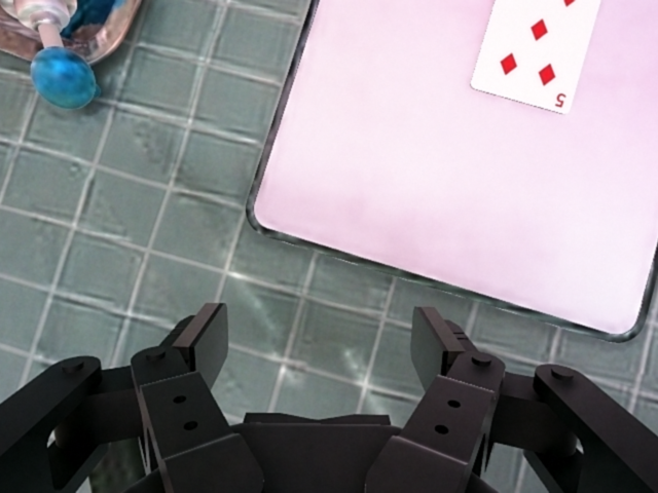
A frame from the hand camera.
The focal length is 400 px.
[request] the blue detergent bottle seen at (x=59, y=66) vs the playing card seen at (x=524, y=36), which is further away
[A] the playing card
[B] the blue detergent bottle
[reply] [A]
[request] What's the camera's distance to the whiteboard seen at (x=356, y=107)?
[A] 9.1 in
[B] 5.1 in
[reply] [A]
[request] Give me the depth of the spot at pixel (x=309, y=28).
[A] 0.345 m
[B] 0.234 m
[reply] [B]
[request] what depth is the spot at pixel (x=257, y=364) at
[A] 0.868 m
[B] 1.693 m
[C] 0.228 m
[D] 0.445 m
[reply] [C]
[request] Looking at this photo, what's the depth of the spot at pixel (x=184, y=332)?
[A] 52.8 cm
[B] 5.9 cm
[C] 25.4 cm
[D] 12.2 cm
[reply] [D]
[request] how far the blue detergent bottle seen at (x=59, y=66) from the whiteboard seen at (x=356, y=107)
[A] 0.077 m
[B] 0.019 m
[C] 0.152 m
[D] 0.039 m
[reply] [C]
